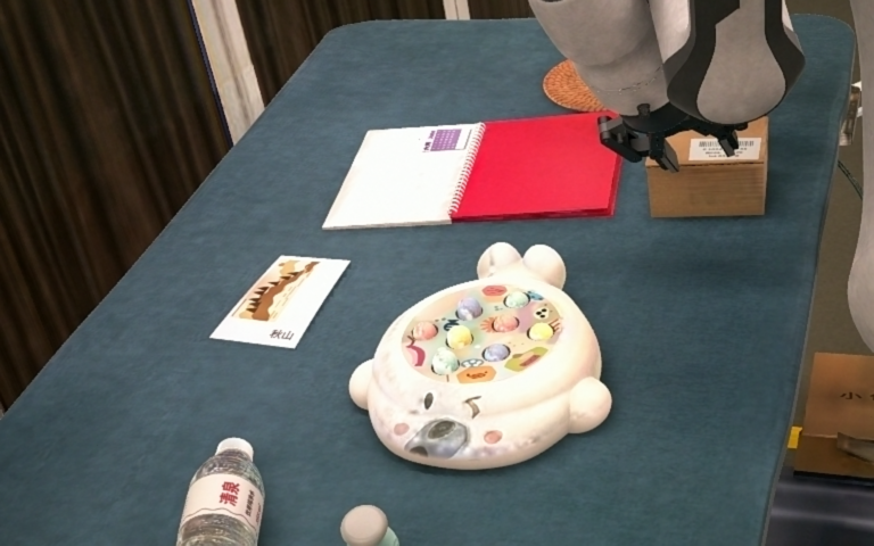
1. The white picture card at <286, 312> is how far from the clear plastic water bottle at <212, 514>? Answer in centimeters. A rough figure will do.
34 centimeters.
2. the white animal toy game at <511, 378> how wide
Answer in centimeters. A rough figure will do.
21 centimeters.
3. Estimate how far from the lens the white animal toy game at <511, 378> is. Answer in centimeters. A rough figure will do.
112 centimeters.
